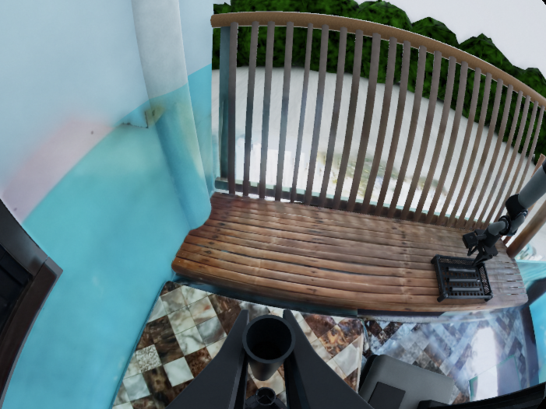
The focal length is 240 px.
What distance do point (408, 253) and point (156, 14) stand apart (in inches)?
38.90

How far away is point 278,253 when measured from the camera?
0.732 meters

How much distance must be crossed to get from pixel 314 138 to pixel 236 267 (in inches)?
18.86

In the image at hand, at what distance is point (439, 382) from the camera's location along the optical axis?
665 millimetres

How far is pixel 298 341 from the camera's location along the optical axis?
0.076 meters

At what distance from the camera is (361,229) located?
2.639ft

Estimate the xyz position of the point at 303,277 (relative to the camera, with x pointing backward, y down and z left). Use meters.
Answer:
(-0.673, 0.214, -0.090)

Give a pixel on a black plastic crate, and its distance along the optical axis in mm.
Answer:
(438, 269), 638 mm

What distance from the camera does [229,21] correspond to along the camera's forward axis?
1.957ft

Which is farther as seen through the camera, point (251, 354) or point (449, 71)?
point (449, 71)

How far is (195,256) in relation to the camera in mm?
708

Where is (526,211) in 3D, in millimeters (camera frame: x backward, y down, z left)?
(-382, 24, -690)

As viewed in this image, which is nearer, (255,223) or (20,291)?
(20,291)

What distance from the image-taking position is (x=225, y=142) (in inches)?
32.78

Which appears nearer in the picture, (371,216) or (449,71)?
(449,71)

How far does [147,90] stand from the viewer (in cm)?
43.1

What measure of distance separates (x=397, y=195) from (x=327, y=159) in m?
0.302

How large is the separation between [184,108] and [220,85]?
0.259 meters

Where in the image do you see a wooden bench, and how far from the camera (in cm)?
(265, 264), 70.1 cm
